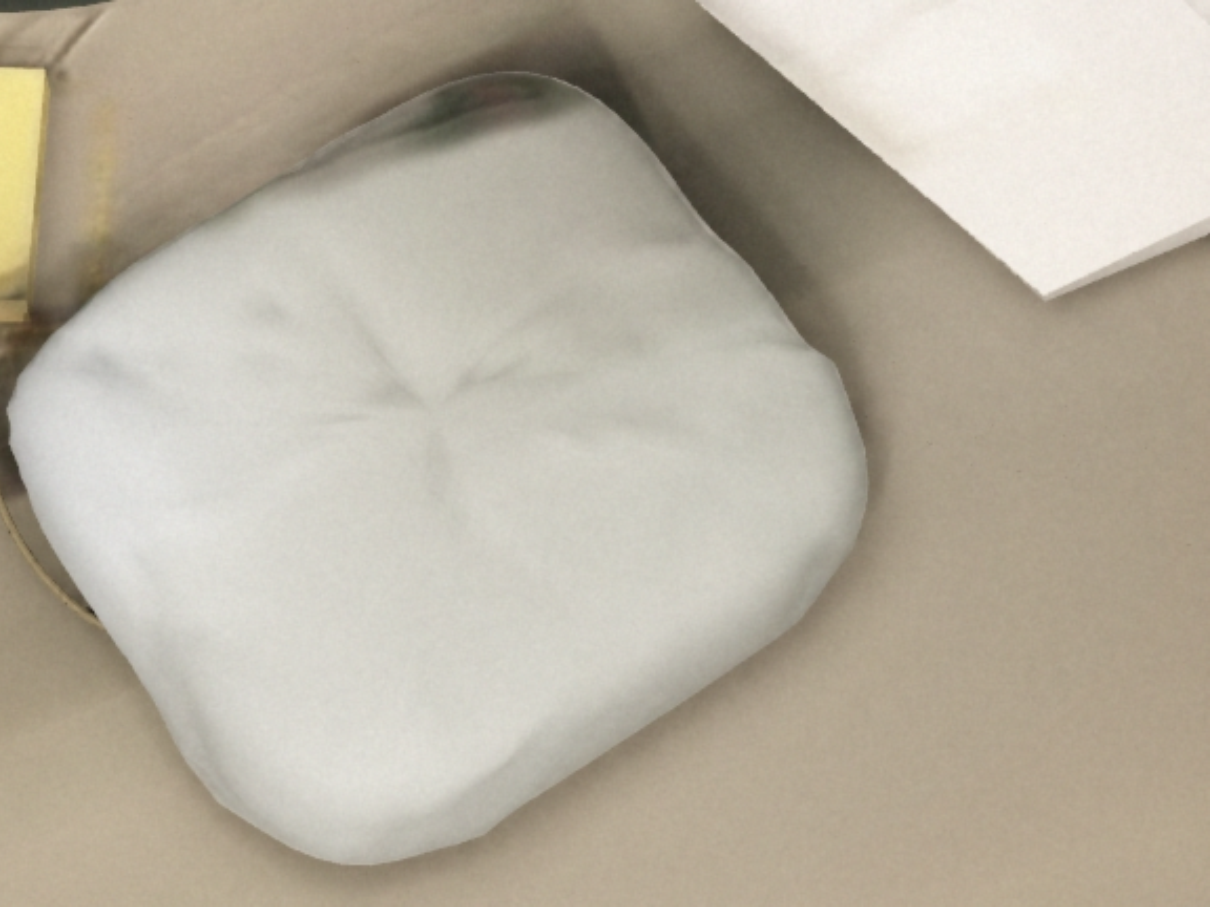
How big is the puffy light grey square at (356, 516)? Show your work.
Physical size ≈ 26.6 cm
Edge pixels: (132, 667), (743, 258)
Size in the image = sqrt((743 - 132)^2 + (667 - 258)^2) = 735 px
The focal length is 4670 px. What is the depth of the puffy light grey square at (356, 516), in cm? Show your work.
Distance from the camera = focal length * physical size / size in the image = 4670 * 26.6 / 735 = 169.0 cm
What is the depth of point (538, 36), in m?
1.811
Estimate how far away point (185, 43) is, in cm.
181.6
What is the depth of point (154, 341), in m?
1.684
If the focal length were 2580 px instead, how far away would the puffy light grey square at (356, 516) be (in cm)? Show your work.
Distance from the camera = focal length * physical size / size in the image = 2580 * 26.6 / 735 = 93.4 cm
